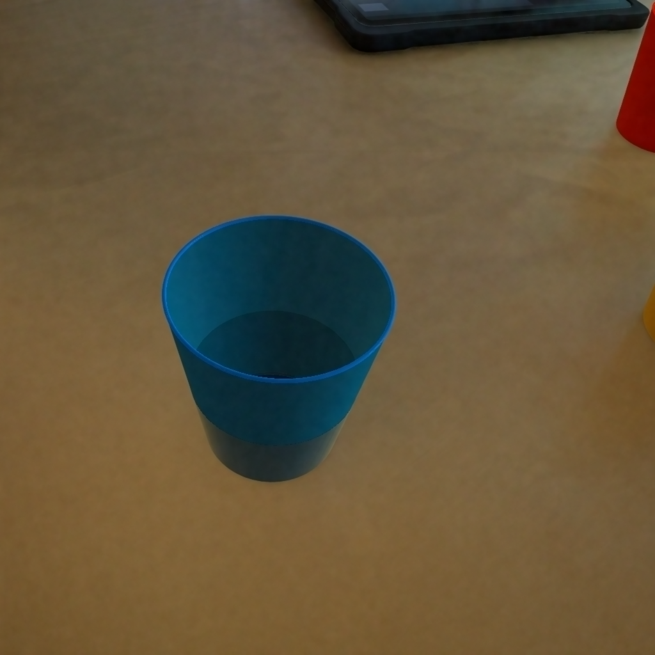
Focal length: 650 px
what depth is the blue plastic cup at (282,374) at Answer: 256 millimeters
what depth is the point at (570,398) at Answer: 312 millimeters
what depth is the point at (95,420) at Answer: 278 millimeters
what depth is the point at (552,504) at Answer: 273 millimeters
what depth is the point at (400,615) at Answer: 237 millimeters
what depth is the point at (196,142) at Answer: 422 millimeters
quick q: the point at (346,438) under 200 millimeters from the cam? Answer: no
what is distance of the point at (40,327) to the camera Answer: 308 millimeters
